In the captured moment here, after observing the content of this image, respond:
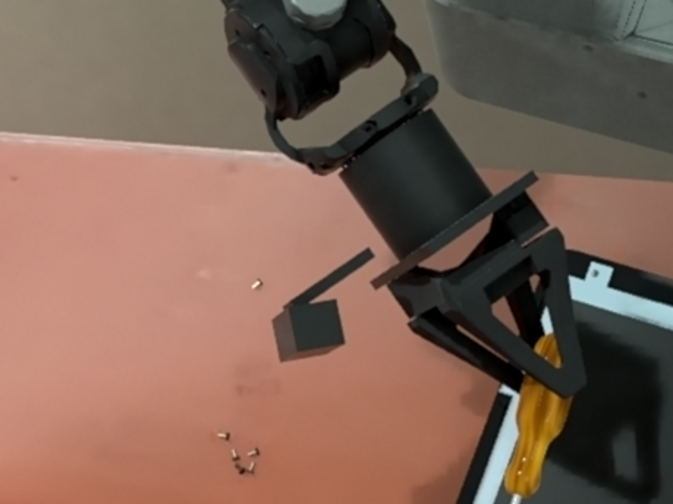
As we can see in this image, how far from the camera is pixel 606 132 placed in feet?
4.55

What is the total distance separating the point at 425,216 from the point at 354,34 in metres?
0.10

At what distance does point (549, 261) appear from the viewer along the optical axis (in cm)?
72.3

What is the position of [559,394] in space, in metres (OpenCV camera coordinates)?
(0.108, 0.070, 0.730)

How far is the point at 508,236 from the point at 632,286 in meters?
0.16

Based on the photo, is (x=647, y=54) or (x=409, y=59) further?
(x=647, y=54)

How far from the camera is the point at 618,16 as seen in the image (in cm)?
123.0

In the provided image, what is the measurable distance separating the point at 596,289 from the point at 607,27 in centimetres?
43.8

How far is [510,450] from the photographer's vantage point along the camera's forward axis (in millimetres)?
825

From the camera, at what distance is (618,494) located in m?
0.81

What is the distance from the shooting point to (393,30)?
75.7 cm

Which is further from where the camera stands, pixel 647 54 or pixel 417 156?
pixel 647 54

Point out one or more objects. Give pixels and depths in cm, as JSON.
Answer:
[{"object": "orange handled screwdriver", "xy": [531, 412], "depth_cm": 73.2}]

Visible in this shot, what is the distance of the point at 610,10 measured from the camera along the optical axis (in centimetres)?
123.1

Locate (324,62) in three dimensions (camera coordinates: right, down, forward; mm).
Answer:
(-6, -91, 721)

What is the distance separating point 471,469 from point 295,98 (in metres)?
0.24

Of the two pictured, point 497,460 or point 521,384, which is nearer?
point 521,384

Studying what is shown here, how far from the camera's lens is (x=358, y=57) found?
0.74 m
